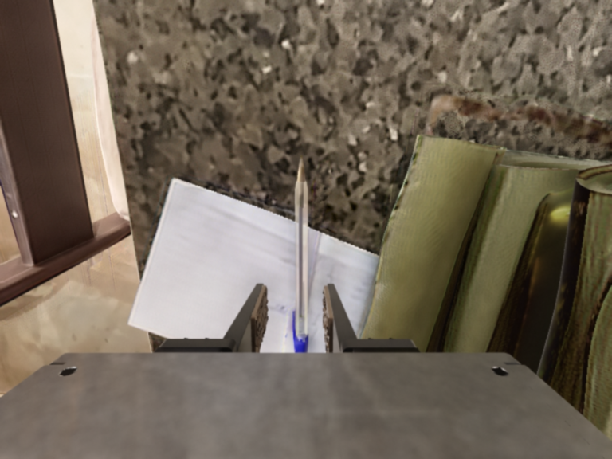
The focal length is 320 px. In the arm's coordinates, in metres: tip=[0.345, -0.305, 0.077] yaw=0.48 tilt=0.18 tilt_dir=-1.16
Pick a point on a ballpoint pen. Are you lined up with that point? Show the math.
Ballpoint pen: pixel (300, 256)
Where the gripper would land: (297, 283)
Error right in the picture ~ 0.002 m
Error up in the picture ~ 0.021 m
Picture right, in the arm's axes = (cos(yaw), sin(yaw)) = (cos(0.48), sin(0.48)) = (0.887, 0.462)
Picture up, in the arm's axes = (-sin(yaw), cos(yaw)) = (-0.462, 0.887)
Move = error right * picture right + error up * picture up = 0.002 * (0.887, 0.462) + 0.021 * (-0.462, 0.887) = (-0.008, 0.020) m
New position = tip + move = (0.345, -0.305) + (-0.008, 0.020) = (0.337, -0.285) m
Distance to move = sqrt((-0.008)**2 + 0.020**2) = 0.022 m
Lined up (within 0.02 m)? 0.022 >= 0.02, so no
